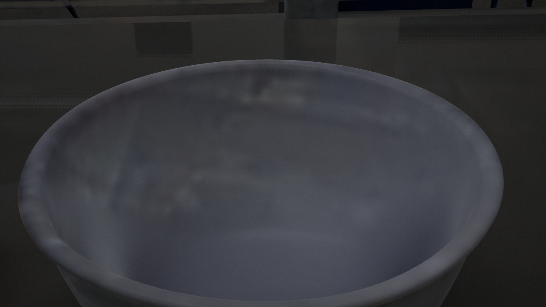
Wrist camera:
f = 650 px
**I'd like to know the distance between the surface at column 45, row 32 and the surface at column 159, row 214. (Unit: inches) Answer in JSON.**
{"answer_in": 11.5}

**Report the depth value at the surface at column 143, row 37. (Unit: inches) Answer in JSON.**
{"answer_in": 18.0}

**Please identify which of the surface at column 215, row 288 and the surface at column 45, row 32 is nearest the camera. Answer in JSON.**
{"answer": "surface at column 215, row 288"}

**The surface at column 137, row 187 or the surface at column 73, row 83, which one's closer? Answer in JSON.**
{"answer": "surface at column 137, row 187"}

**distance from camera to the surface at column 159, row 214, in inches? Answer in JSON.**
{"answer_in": 8.9}

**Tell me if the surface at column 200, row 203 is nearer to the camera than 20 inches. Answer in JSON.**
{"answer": true}

